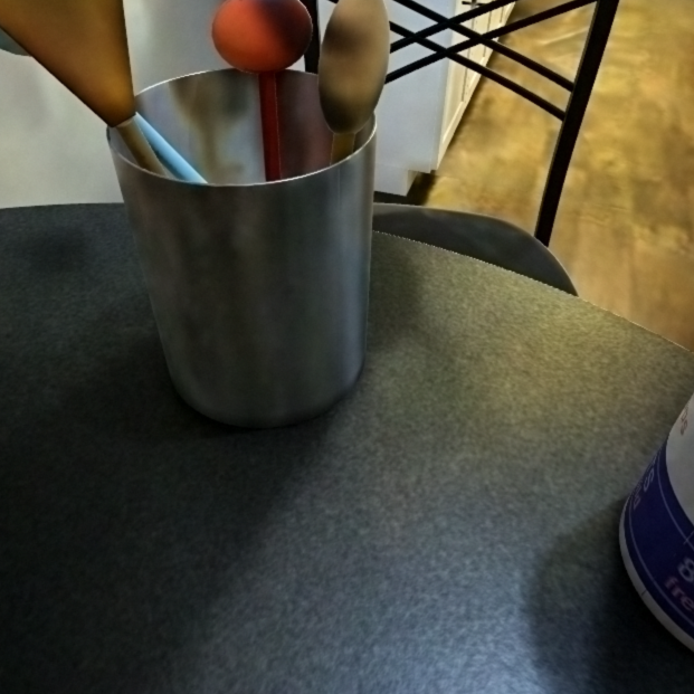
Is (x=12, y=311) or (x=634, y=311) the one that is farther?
(x=634, y=311)

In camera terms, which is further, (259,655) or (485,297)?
(485,297)

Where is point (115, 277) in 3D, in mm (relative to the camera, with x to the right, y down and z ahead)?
(-165, -49, 447)

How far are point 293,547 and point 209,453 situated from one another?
0.238ft

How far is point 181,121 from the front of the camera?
13.18 inches

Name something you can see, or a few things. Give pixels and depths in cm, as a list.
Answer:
- wooden spoon (341, 63): 23.2 cm
- red utensil (269, 40): 30.9 cm
- black chair (476, 235): 97.9 cm

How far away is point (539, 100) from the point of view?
3.236ft

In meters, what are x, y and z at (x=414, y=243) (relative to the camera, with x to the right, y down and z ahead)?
(0.051, -0.080, 0.483)

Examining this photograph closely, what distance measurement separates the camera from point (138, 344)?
1.308 ft

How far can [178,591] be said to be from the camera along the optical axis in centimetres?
28.6

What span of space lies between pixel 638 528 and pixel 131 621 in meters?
0.228

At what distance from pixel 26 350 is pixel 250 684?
251 millimetres

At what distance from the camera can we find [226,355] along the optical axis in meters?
0.313

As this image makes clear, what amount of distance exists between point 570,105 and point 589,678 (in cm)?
89.4

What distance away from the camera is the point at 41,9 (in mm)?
229

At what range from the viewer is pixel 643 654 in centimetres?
27.0

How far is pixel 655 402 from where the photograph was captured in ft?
1.219

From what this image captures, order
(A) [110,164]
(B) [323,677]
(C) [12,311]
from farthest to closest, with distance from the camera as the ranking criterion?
(A) [110,164] > (C) [12,311] > (B) [323,677]
